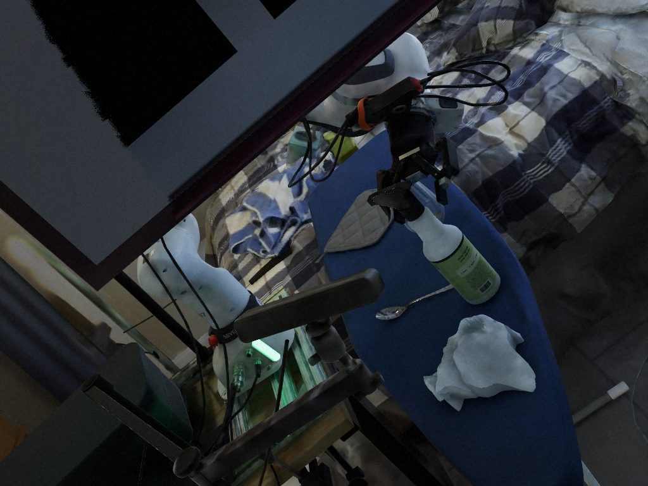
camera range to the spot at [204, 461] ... 0.8 m
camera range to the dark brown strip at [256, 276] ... 2.1 m
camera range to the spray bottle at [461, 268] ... 1.0 m
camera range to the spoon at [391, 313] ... 1.2 m
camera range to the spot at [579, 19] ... 2.0 m
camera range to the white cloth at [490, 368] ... 0.9 m
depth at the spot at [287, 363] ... 1.5 m
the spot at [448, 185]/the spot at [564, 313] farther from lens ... the spot at [564, 313]
